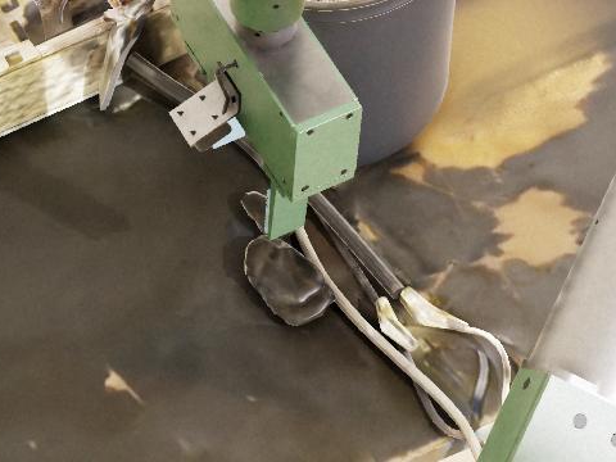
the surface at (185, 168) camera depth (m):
2.18
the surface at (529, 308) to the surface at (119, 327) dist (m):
0.26
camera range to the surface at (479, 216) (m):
2.15
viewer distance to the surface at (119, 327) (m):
2.11
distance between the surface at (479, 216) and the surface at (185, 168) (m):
0.20
